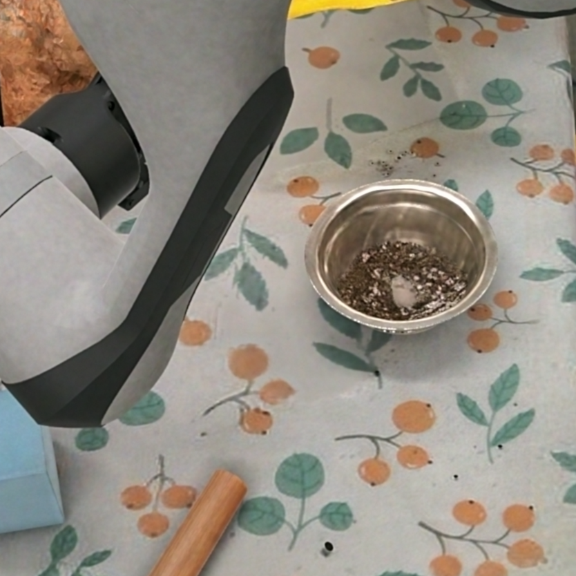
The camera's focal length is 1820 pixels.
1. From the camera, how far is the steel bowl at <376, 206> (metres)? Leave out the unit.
1.32
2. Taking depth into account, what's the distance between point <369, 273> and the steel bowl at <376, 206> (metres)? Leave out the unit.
0.05
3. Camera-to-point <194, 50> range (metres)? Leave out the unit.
0.77
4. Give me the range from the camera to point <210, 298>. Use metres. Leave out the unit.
1.32
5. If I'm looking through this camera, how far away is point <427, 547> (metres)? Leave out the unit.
1.18
